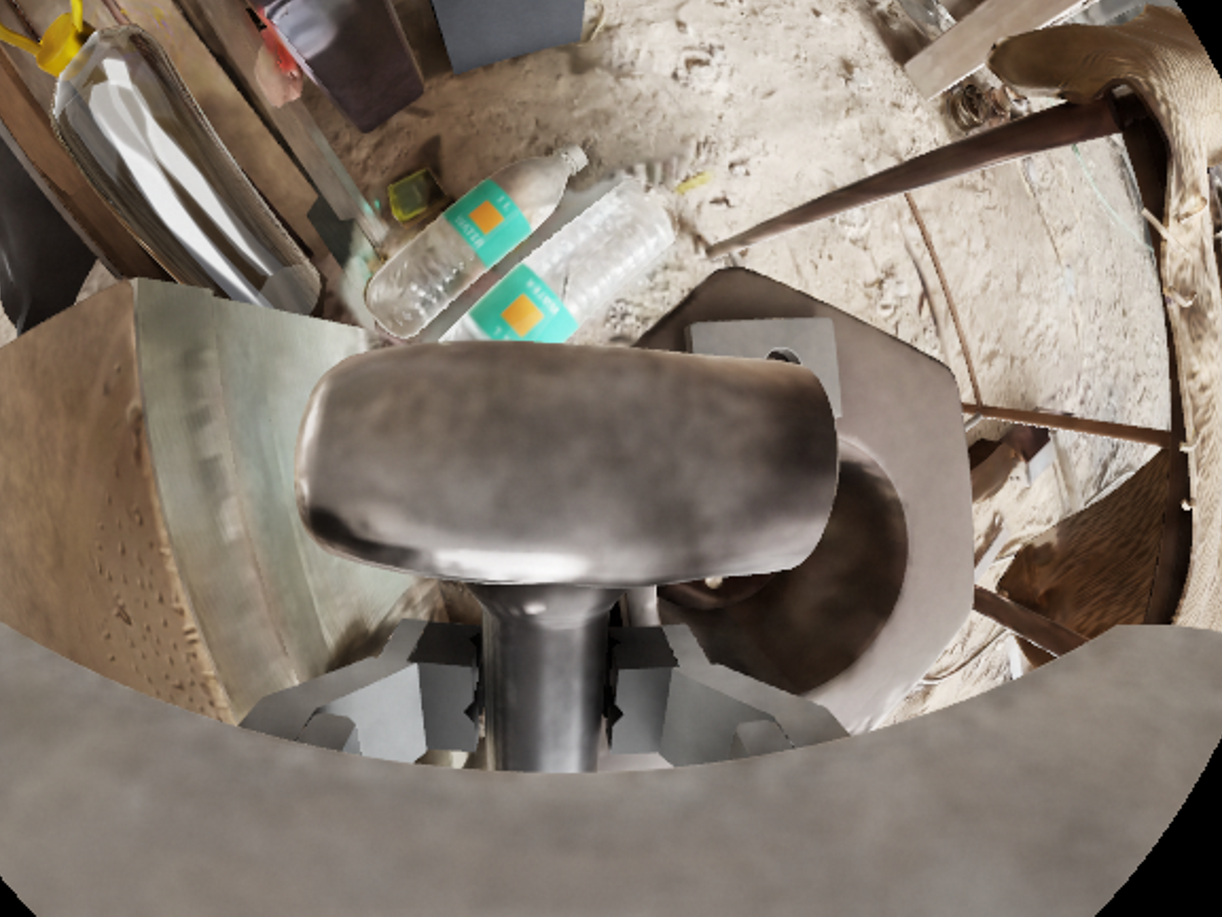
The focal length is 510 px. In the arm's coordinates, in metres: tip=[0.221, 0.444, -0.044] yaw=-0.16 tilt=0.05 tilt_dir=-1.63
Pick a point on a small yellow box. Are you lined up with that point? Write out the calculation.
Small yellow box: at (409, 202)
Where the gripper would land: (543, 594)
Error right in the picture: about -0.135 m
Error up in the picture: about 0.201 m
Picture right, in the arm's axes = (cos(yaw), sin(yaw)) = (cos(-0.16), sin(-0.16)) = (0.987, -0.159)
Picture up, in the arm's axes = (-sin(yaw), cos(yaw)) = (0.159, 0.987)
Move = error right * picture right + error up * picture up = -0.135 * (0.987, -0.159) + 0.201 * (0.159, 0.987) = (-0.101, 0.220) m
New position = tip + move = (0.221, 0.444) + (-0.101, 0.220) = (0.120, 0.664) m
Distance to move = sqrt((-0.101)^2 + 0.220^2) = 0.242 m
Lined up (within 0.02 m)? 0.242 >= 0.02, so no
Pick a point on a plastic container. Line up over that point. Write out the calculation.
Plastic container: at (339, 49)
Where the gripper would land: (543, 594)
Error right in the picture: about -0.176 m
Error up in the picture: about 0.303 m
Picture right, in the arm's axes = (cos(yaw), sin(yaw)) = (cos(-0.16), sin(-0.16)) = (0.987, -0.159)
Picture up, in the arm's axes = (-sin(yaw), cos(yaw)) = (0.159, 0.987)
Move = error right * picture right + error up * picture up = -0.176 * (0.987, -0.159) + 0.303 * (0.159, 0.987) = (-0.126, 0.327) m
New position = tip + move = (0.221, 0.444) + (-0.126, 0.327) = (0.095, 0.771) m
Distance to move = sqrt((-0.126)^2 + 0.327^2) = 0.350 m
Lined up before the move (within 0.02 m)? 0.350 >= 0.02, so no
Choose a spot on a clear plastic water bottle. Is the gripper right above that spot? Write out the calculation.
Clear plastic water bottle: at (630, 231)
Where the gripper would land: (543, 594)
Error right in the picture: about 0.067 m
Error up in the picture: about 0.167 m
Picture right, in the arm's axes = (cos(yaw), sin(yaw)) = (cos(-0.16), sin(-0.16)) = (0.987, -0.159)
Picture up, in the arm's axes = (-sin(yaw), cos(yaw)) = (0.159, 0.987)
Move = error right * picture right + error up * picture up = 0.067 * (0.987, -0.159) + 0.167 * (0.159, 0.987) = (0.093, 0.154) m
New position = tip + move = (0.221, 0.444) + (0.093, 0.154) = (0.314, 0.598) m
Distance to move = sqrt(0.093^2 + 0.154^2) = 0.180 m
Lined up (within 0.02 m)? 0.180 >= 0.02, so no
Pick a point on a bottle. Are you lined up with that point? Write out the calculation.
Bottle: at (437, 257)
Where the gripper would land: (543, 594)
Error right in the picture: about -0.092 m
Error up in the picture: about 0.135 m
Picture right, in the arm's axes = (cos(yaw), sin(yaw)) = (cos(-0.16), sin(-0.16)) = (0.987, -0.159)
Picture up, in the arm's axes = (-sin(yaw), cos(yaw)) = (0.159, 0.987)
Move = error right * picture right + error up * picture up = -0.092 * (0.987, -0.159) + 0.135 * (0.159, 0.987) = (-0.069, 0.148) m
New position = tip + move = (0.221, 0.444) + (-0.069, 0.148) = (0.152, 0.592) m
Distance to move = sqrt((-0.069)^2 + 0.148^2) = 0.163 m
Lined up (within 0.02 m)? 0.163 >= 0.02, so no
